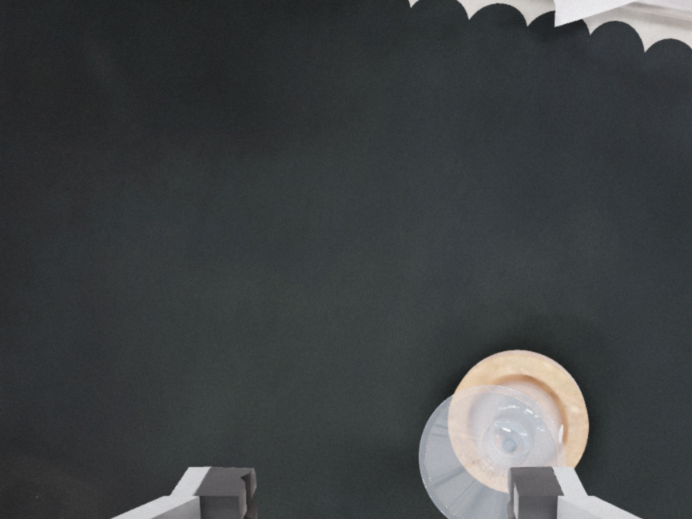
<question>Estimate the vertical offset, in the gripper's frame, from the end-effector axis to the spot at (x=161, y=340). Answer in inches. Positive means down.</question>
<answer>2.0</answer>
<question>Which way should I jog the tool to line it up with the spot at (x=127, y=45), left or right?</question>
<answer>left</answer>
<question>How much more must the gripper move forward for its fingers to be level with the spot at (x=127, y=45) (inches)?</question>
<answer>14.4</answer>
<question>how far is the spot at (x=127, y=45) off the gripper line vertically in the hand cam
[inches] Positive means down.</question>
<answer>-5.4</answer>
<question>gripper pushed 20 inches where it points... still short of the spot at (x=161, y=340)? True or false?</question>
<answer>False</answer>
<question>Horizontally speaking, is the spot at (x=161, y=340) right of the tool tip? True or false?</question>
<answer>False</answer>
